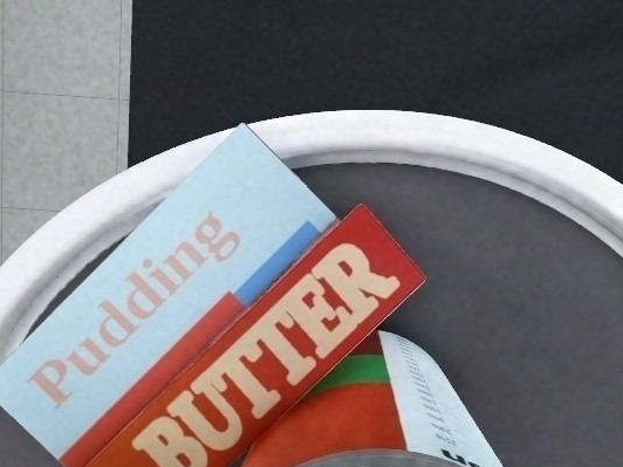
What's the depth to the butter box at column 239, row 403?
87 mm

How far back from the lens is the spot at pixel column 584, row 26?
283 mm

Let me know the depth of the spot at pixel column 163, row 277.
93 mm

How far is the spot at pixel column 168, row 186 from where the picture was taken?
136 mm

distance from camera to the spot at pixel column 511, row 386?
132 mm

